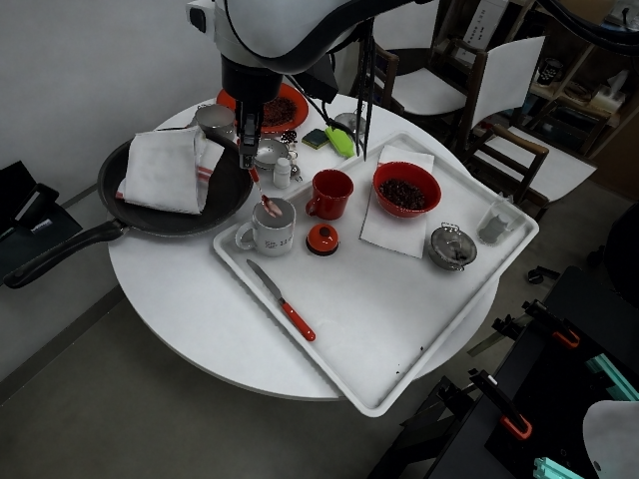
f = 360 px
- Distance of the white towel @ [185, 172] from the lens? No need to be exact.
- Around 74 centimetres.
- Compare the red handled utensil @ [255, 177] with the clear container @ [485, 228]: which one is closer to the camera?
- The red handled utensil.
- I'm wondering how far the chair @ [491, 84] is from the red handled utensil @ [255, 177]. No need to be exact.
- Around 140 centimetres.
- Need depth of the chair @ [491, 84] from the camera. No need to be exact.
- Around 154 centimetres.
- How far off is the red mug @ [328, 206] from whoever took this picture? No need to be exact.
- Around 76 centimetres.
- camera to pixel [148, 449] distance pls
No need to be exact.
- Around 111 centimetres.
